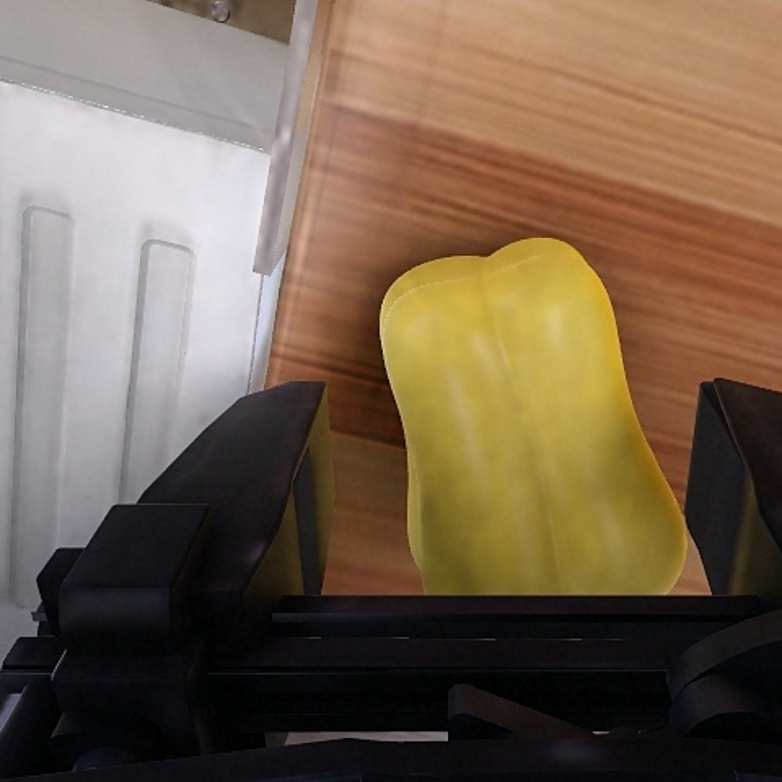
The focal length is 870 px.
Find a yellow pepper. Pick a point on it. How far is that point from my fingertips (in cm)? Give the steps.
Where the fingertips would meet: at (510, 436), depth ≈ 12.5 cm
Yellow pepper: at (510, 393), depth ≈ 12.3 cm
Forward = object depth − fingertip depth = 12.3 − 12.5 = -0.2 cm
Right of the fingertips ≈ 0.0 cm
Down from the fingertips ≈ -0.6 cm
Total distance = √(forward² + right² + down²) = √((-0.2)² + 0.0² + (-0.6)²) = 0.6 cm
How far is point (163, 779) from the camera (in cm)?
6.5
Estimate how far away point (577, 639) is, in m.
0.084
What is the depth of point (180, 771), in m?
0.065
